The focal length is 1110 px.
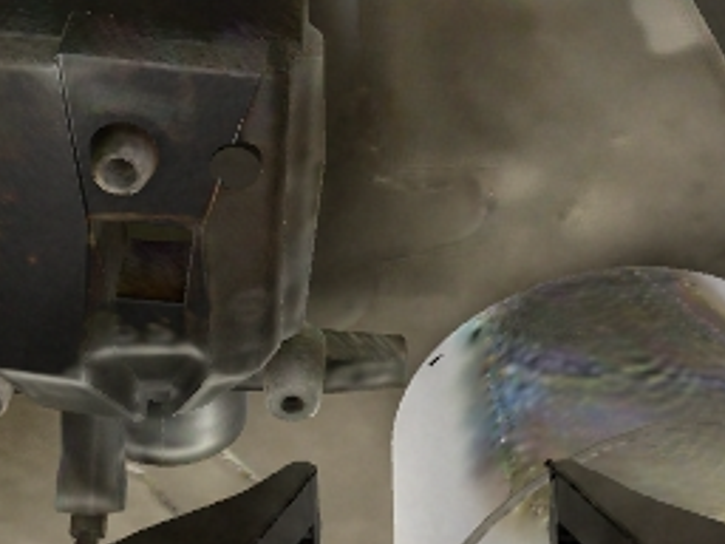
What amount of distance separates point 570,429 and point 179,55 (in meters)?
0.14

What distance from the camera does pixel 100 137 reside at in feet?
0.82

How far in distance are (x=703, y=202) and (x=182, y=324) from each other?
0.17m

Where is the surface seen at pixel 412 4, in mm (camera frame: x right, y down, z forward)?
(14, -74, 305)

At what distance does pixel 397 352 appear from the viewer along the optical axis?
0.33m

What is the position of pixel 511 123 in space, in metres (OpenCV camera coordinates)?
(0.045, -0.044, 0.329)

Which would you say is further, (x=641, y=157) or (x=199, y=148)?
(x=641, y=157)

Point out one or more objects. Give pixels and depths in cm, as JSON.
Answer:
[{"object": "dark grey mechanical component", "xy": [137, 126], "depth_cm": 25.1}]

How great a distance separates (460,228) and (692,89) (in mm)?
83

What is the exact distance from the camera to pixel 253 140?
256mm

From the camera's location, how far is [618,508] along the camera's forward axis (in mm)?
151

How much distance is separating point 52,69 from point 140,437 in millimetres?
131

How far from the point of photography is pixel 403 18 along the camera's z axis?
0.31 m

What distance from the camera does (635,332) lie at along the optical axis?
1.087ft

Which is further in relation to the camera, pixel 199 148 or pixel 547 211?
pixel 547 211

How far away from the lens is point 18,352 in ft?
0.95

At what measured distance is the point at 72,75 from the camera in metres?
0.24
